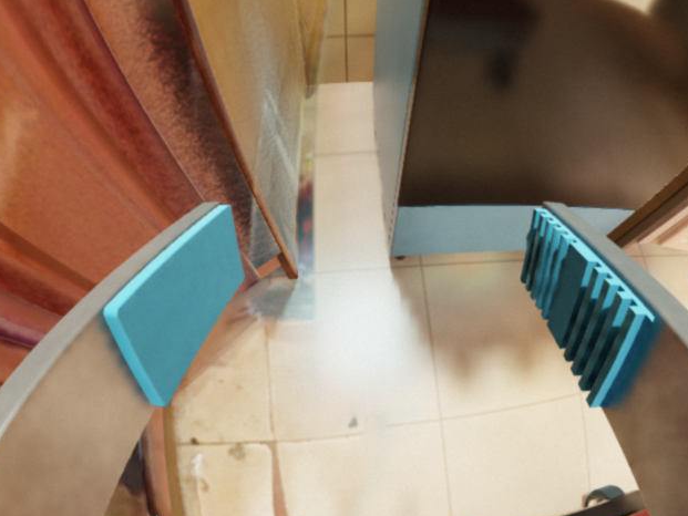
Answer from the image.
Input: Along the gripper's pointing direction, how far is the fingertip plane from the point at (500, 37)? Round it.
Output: 0.27 metres.
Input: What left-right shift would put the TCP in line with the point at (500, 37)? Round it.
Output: 0.11 metres right.
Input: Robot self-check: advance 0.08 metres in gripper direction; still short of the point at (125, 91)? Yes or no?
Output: Yes.
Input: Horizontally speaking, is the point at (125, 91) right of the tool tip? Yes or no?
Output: No.
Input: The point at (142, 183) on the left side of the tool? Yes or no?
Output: Yes.
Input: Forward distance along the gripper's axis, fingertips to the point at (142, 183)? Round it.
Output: 0.20 metres.
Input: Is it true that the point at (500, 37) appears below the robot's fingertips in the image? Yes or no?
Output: No.
